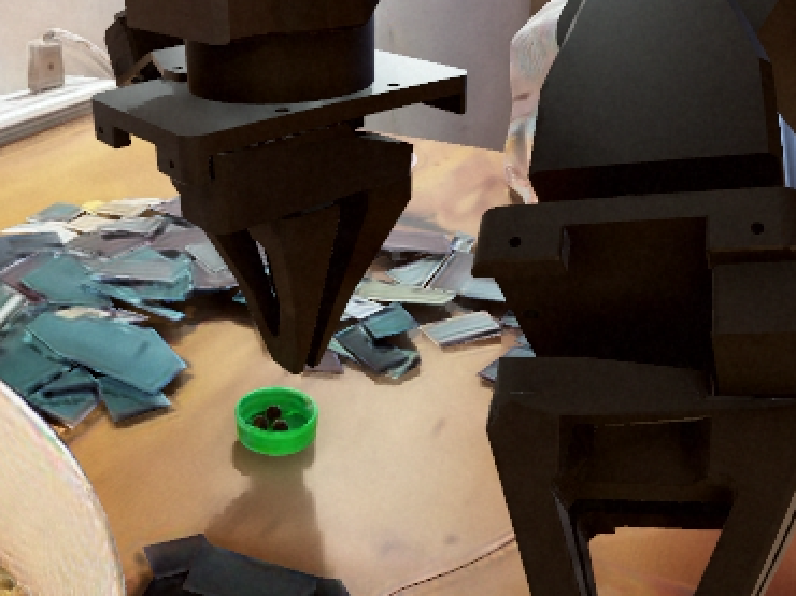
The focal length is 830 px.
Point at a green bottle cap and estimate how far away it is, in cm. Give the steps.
Pixel: (295, 440)
Edge pixels: (236, 421), (317, 421)
Size in the image = 317 - 236 = 81 px
Actual size ≈ 2.9 cm
Distance = focal length × actual size / size in the image = 830 × 2.9 / 81 = 29.7 cm
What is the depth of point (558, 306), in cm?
17.4
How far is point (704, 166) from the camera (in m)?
0.162
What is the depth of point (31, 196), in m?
0.523
